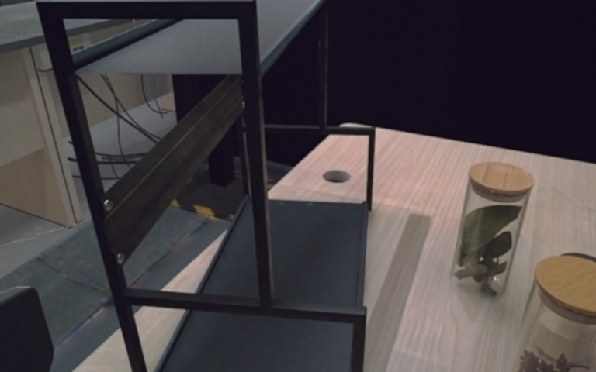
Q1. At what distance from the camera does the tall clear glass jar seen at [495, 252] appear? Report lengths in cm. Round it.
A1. 55 centimetres

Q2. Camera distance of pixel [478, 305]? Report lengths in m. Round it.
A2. 0.59 metres

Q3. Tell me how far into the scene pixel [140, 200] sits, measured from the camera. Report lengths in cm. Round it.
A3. 43 centimetres

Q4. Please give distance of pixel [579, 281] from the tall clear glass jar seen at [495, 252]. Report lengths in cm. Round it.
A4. 16 centimetres

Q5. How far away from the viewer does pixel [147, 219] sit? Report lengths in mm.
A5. 433 millimetres

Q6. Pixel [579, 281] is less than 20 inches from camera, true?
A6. Yes

